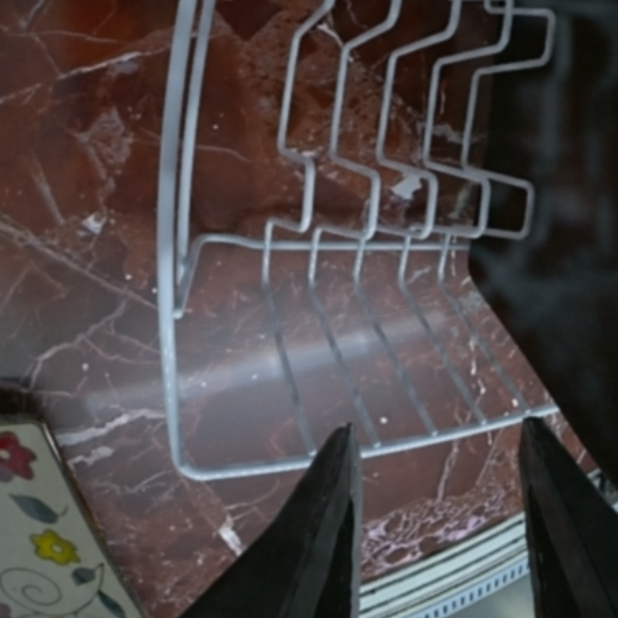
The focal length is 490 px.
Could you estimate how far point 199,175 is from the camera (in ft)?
0.78

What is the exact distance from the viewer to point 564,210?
171 millimetres

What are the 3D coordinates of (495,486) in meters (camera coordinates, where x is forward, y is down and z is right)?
(0.400, 0.163, 0.158)

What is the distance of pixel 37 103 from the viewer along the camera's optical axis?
0.665 ft

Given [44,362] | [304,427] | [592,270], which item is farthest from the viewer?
[44,362]

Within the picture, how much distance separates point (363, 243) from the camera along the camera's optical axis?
9.80 inches

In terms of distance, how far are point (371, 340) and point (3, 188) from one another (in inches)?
8.91

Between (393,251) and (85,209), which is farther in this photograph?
(393,251)

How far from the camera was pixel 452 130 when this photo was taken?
26.6 centimetres

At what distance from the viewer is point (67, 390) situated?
0.26 m

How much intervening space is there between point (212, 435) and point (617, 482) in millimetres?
239

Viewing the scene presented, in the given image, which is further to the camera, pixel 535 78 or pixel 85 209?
pixel 85 209

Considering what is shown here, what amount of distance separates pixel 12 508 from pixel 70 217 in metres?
0.19

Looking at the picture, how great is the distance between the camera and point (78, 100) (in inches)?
8.20

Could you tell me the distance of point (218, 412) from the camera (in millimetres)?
292

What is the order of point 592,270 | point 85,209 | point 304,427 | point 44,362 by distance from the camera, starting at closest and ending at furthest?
point 592,270
point 304,427
point 85,209
point 44,362

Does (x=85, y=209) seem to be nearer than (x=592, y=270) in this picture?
No

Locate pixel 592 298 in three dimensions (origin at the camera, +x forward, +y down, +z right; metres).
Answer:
(0.143, -0.002, 0.092)

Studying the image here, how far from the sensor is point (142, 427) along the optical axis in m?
0.28

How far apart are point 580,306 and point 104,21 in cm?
24.1

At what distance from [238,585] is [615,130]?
0.520ft

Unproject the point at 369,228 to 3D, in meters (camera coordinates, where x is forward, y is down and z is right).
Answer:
(0.180, -0.030, 0.022)

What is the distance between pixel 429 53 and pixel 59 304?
0.24m
